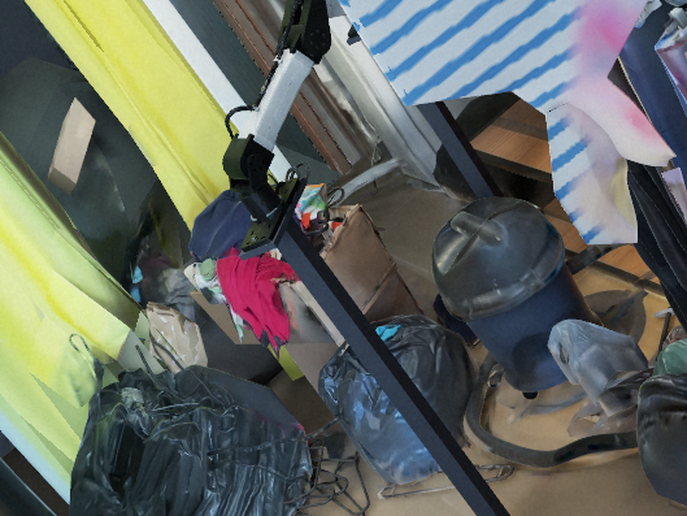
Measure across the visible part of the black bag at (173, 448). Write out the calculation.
Real size ≈ 60.7 cm
Edges: (87, 420), (307, 493)
Apparent size = √((307 - 87)² + (493 - 420)²) = 232 px
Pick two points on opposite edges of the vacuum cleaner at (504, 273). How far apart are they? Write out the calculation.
Real size ≈ 46.8 cm
Edges: (467, 205), (564, 381)
Apparent size = √((564 - 467)² + (381 - 205)²) = 201 px
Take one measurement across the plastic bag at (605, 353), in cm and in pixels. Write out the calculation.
Real size ≈ 15.7 cm
Edges: (577, 384), (624, 334)
Apparent size = √((624 - 577)² + (384 - 334)²) = 69 px
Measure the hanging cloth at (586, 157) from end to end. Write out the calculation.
Real size ≈ 24.7 cm
Edges: (578, 108), (602, 244)
Apparent size = √((602 - 578)² + (244 - 108)²) = 138 px
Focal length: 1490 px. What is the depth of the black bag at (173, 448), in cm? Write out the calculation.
Depth = focal length × real size / apparent size = 1490 × 60.7 / 232 = 389.8 cm
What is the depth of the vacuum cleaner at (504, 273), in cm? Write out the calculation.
Depth = focal length × real size / apparent size = 1490 × 46.8 / 201 = 346.9 cm
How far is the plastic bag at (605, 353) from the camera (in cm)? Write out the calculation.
Depth = focal length × real size / apparent size = 1490 × 15.7 / 69 = 339.0 cm
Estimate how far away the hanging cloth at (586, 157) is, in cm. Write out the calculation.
Depth = focal length × real size / apparent size = 1490 × 24.7 / 138 = 266.7 cm
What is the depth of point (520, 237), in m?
3.33
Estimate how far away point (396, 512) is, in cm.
352.5
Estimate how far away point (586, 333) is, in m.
3.33
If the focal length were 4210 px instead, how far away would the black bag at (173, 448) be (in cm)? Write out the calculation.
Depth = focal length × real size / apparent size = 4210 × 60.7 / 232 = 1101.5 cm
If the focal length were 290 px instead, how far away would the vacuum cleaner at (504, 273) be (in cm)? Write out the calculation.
Depth = focal length × real size / apparent size = 290 × 46.8 / 201 = 67.5 cm
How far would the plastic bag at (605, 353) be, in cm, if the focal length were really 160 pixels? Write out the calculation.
Depth = focal length × real size / apparent size = 160 × 15.7 / 69 = 36.4 cm
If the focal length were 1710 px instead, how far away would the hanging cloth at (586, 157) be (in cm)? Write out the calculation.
Depth = focal length × real size / apparent size = 1710 × 24.7 / 138 = 306.1 cm
